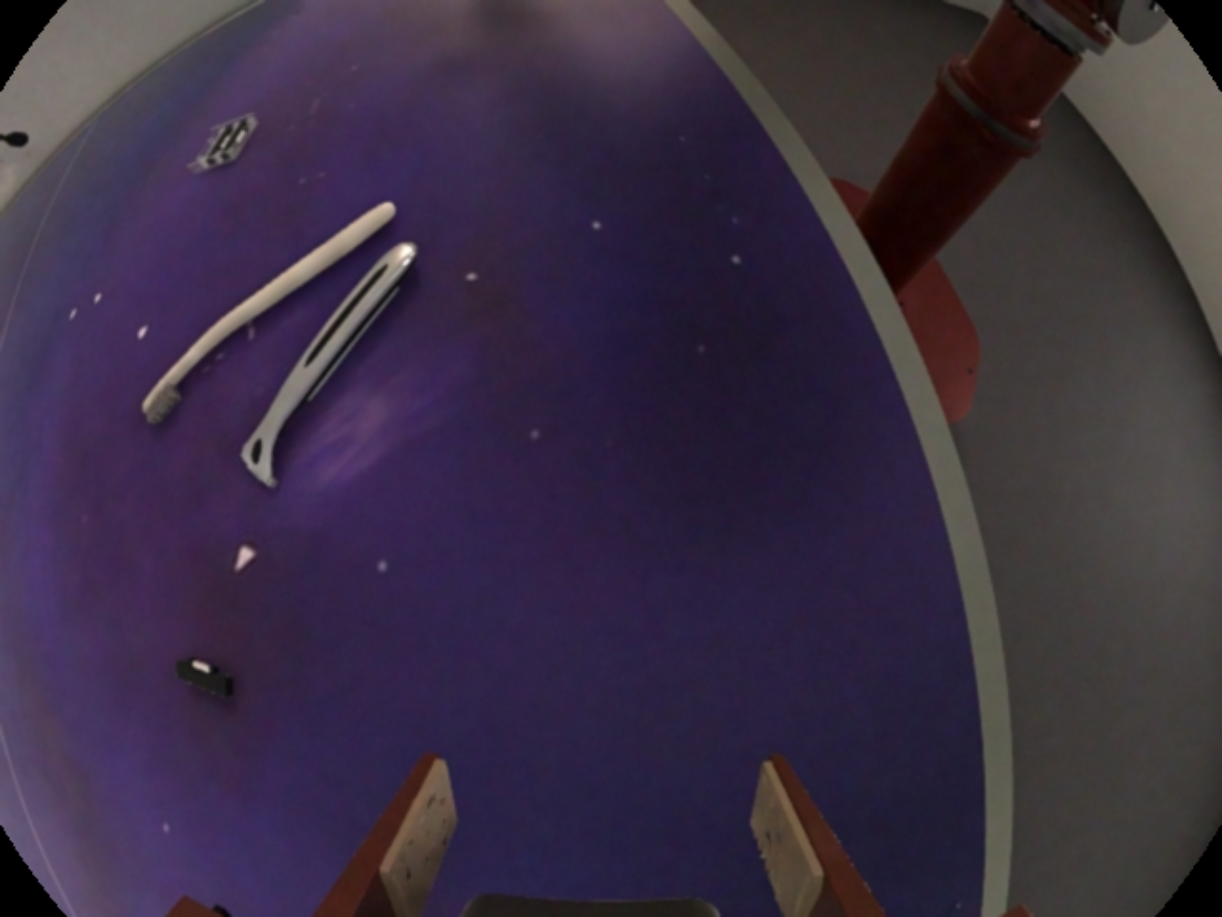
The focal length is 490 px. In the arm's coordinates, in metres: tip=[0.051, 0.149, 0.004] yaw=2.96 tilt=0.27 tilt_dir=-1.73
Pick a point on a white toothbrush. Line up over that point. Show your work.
White toothbrush: pixel (272, 293)
Spot straight below the gripper: (606, 718)
Offset right in the picture ≈ -0.172 m
Offset up in the picture ≈ 0.184 m
Picture right, in the arm's axes = (cos(yaw), sin(yaw)) = (cos(2.96), sin(2.96)) = (-0.984, 0.181)
Picture up, in the arm's axes = (-sin(yaw), cos(yaw)) = (-0.181, -0.984)
Move = offset right × picture right + offset up × picture up = -0.172 × (-0.984, 0.181) + 0.184 × (-0.181, -0.984) = (0.136, -0.212) m
Goal = tip + move = (0.051, 0.149) + (0.136, -0.212) = (0.187, -0.063) m
Length of the move = √(0.136² + (-0.212)²) = 0.252 m
Already lined up (within 0.02 m)? 0.252 ≥ 0.02, so no
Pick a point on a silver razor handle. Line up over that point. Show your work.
Silver razor handle: pixel (287, 404)
Spot straight below the gripper: (606, 718)
Offset right in the picture ≈ -0.141 m
Offset up in the picture ≈ 0.121 m
Picture right, in the arm's axes = (cos(yaw), sin(yaw)) = (cos(2.96), sin(2.96)) = (-0.984, 0.181)
Picture up, in the arm's axes = (-sin(yaw), cos(yaw)) = (-0.181, -0.984)
Move = offset right × picture right + offset up × picture up = -0.141 × (-0.984, 0.181) + 0.121 × (-0.181, -0.984) = (0.117, -0.145) m
Goal = tip + move = (0.051, 0.149) + (0.117, -0.145) = (0.168, 0.004) m
Length of the move = √(0.117² + (-0.145)²) = 0.186 m
Already lined up (within 0.02 m)? 0.186 ≥ 0.02, so no
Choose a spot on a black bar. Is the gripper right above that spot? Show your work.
Black bar: pixel (199, 679)
Spot straight below the gripper: (606, 718)
Offset right in the picture ≈ -0.196 m
Offset up in the picture ≈ -0.010 m, after correcting for the viewing angle (in raw pixels, the point is above the landing spot)
Picture right, in the arm's axes = (cos(yaw), sin(yaw)) = (cos(2.96), sin(2.96)) = (-0.984, 0.181)
Picture up, in the arm's axes = (-sin(yaw), cos(yaw)) = (-0.181, -0.984)
Move = offset right × picture right + offset up × picture up = -0.196 × (-0.984, 0.181) + (-0.010) × (-0.181, -0.984) = (0.195, -0.026) m
Goal = tip + move = (0.051, 0.149) + (0.195, -0.026) = (0.246, 0.123) m
Length of the move = √(0.195² + (-0.026)²) = 0.197 m
Lined up (within 0.02 m)? 0.197 ≥ 0.02, so no
